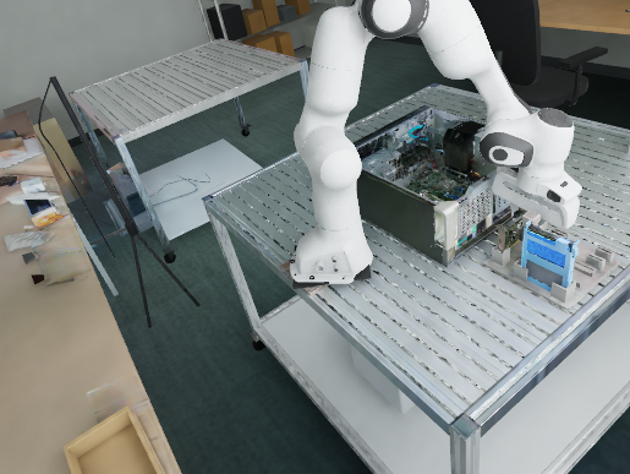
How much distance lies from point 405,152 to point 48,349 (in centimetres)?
121.4

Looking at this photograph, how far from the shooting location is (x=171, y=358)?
2257mm

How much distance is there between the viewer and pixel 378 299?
1.167 metres

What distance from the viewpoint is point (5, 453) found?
110.5 cm

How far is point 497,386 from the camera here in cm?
93.2

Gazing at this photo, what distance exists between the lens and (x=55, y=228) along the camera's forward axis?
6.221ft

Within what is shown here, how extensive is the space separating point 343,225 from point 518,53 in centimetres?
191.5

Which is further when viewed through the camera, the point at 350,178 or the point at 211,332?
the point at 211,332

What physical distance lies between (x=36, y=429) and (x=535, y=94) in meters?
2.738

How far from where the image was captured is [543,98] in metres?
2.597

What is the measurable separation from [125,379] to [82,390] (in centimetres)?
11.2

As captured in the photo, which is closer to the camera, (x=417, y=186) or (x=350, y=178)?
(x=350, y=178)

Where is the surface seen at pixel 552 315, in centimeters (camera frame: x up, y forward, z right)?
(-16.8, 103.8, 51.3)

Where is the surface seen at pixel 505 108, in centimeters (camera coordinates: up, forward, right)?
(29.0, 106.0, 42.9)

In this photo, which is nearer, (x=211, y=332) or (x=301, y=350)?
(x=301, y=350)

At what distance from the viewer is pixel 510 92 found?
105.4 centimetres

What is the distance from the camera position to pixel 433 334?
1.054 meters
